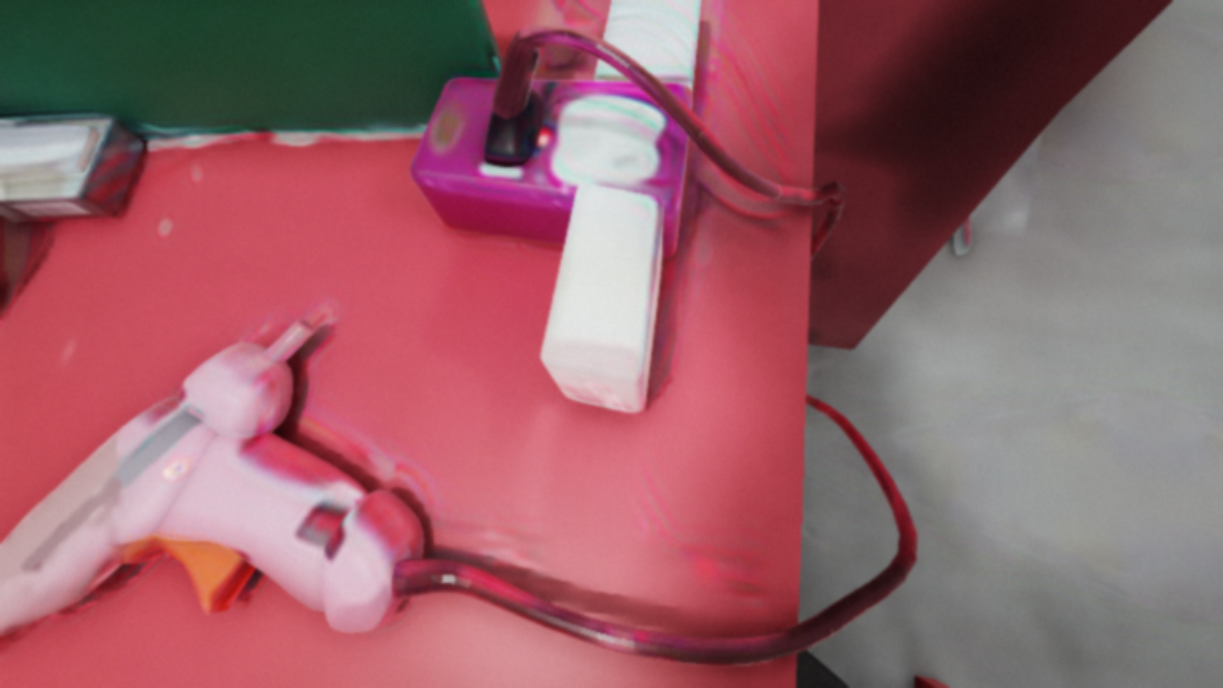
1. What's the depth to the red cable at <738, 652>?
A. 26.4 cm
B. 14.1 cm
B
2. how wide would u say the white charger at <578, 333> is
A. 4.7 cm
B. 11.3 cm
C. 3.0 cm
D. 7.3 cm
C
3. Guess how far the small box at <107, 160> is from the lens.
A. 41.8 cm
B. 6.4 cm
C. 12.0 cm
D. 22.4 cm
D
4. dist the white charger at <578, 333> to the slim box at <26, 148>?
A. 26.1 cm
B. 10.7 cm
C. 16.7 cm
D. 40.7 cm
A
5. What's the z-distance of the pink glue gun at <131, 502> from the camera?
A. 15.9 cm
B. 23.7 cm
A
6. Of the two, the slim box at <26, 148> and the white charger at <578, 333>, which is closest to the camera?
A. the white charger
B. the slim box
A
